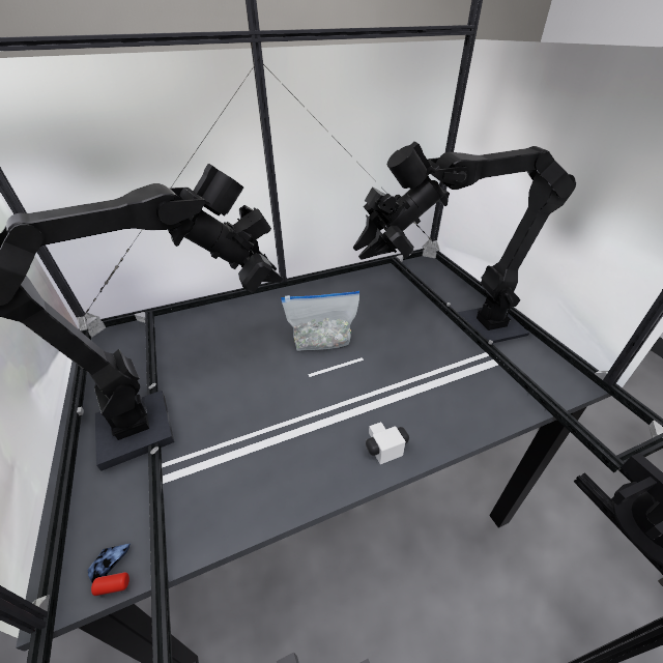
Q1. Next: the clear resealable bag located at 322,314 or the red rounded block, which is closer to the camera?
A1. Pretty sure it's the red rounded block.

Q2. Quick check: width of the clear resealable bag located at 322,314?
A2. It measures about 161 mm.

